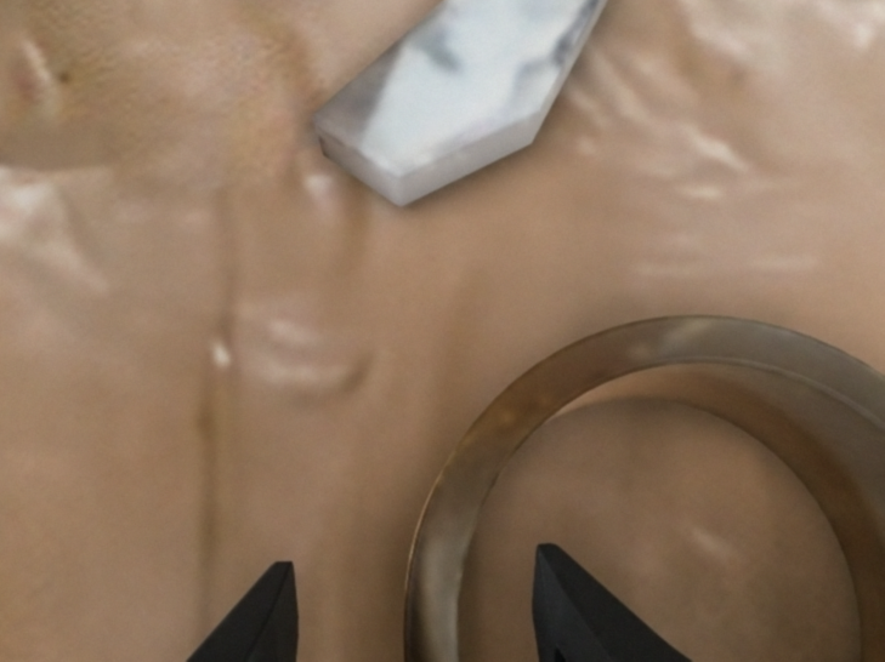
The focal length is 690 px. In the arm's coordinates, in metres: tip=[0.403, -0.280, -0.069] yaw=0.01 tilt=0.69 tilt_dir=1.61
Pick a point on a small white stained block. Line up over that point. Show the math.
Small white stained block: pixel (527, 22)
Where the gripper would land: (414, 571)
Error right in the picture ≈ 0.027 m
Error up in the picture ≈ 0.114 m
Picture right, in the arm's axes = (cos(yaw), sin(yaw)) = (cos(0.01), sin(0.01)) = (1.000, 0.010)
Picture up, in the arm's axes = (-sin(yaw), cos(yaw)) = (-0.010, 1.000)
Move = error right × picture right + error up × picture up = 0.027 × (1.000, 0.010) + 0.114 × (-0.010, 1.000) = (0.026, 0.114) m
Goal = tip + move = (0.403, -0.280) + (0.026, 0.114) = (0.429, -0.166) m
Distance to move = √(0.026² + 0.114²) = 0.117 m
Lined up before moving (within 0.02 m)? 0.117 ≥ 0.02, so no
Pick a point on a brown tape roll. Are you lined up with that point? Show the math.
Brown tape roll: pixel (829, 397)
Where the gripper would land: (414, 571)
Error right in the picture ≈ 0.067 m
Error up in the picture ≈ 0.026 m
Picture right, in the arm's axes = (cos(yaw), sin(yaw)) = (cos(0.01), sin(0.01)) = (1.000, 0.010)
Picture up, in the arm's axes = (-sin(yaw), cos(yaw)) = (-0.010, 1.000)
Move = error right × picture right + error up × picture up = 0.067 × (1.000, 0.010) + 0.026 × (-0.010, 1.000) = (0.067, 0.027) m
Goal = tip + move = (0.403, -0.280) + (0.067, 0.027) = (0.470, -0.253) m
Distance to move = √(0.067² + 0.027²) = 0.072 m
Lined up (within 0.02 m)? 0.072 ≥ 0.02, so no
